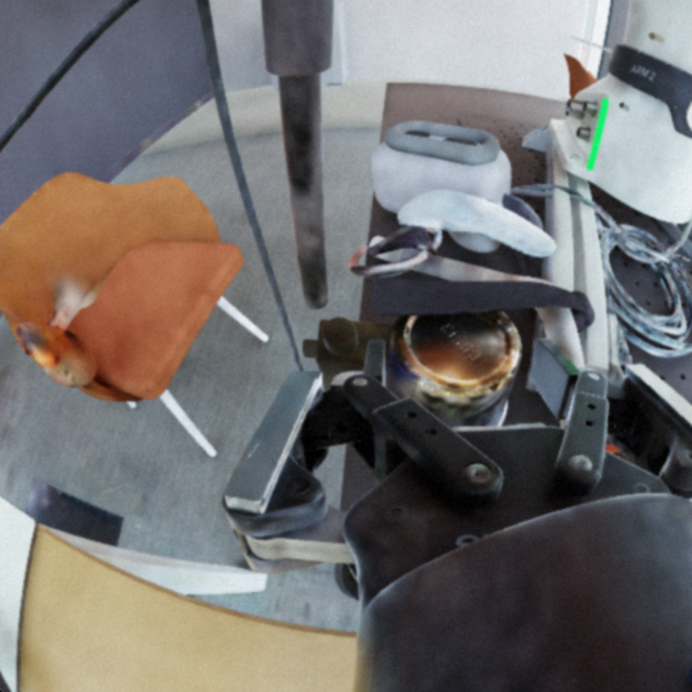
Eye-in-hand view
the depth at the chair at <154, 242>? In inches, please. Digits only.
40.8
Is it more than 4.2 in from the camera to the point at <161, 608>? (Y/N)
Y.
With the grey cable coil at <612, 237> as zero, what's the depth of the point at <190, 382>? In inches, please. Digits only.
39.4
Estimate depth: the point at <476, 482>. In inches, please. Digits only.
2.7
Going by depth from the camera, is the point at <228, 374> the nearer one relative to the point at <622, 282>? (Y/N)
N.
